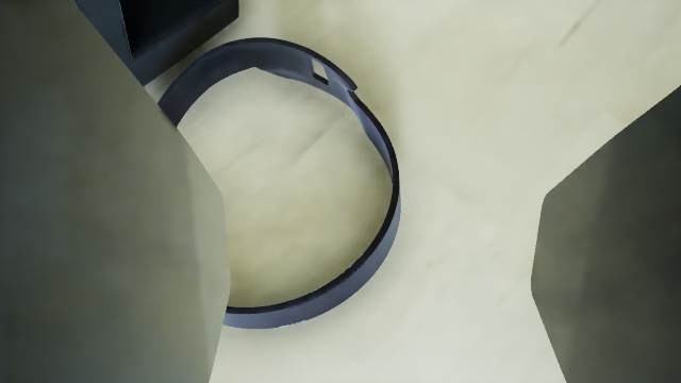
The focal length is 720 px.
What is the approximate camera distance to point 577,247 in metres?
0.062

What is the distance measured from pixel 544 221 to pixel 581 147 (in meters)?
0.104

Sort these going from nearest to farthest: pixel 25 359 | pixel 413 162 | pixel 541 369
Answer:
pixel 25 359 → pixel 541 369 → pixel 413 162

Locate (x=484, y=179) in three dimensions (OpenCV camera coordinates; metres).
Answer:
(0.033, -0.003, 0.166)

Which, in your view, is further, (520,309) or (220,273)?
(520,309)

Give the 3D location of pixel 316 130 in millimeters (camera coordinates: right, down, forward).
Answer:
(-6, -15, 172)

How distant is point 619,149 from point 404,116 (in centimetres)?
12.2

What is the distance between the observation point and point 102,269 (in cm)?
3.9

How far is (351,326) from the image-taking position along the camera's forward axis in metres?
0.151

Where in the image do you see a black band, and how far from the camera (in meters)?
[291, 57], 0.162 meters

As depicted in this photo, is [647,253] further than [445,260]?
No

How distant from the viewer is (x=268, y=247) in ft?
0.522

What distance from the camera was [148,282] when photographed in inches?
1.86

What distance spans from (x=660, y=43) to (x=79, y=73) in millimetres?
177

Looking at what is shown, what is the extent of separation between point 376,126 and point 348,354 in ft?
0.161

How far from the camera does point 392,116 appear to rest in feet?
0.570

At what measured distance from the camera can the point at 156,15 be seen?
0.565 ft

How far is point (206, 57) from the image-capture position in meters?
0.160
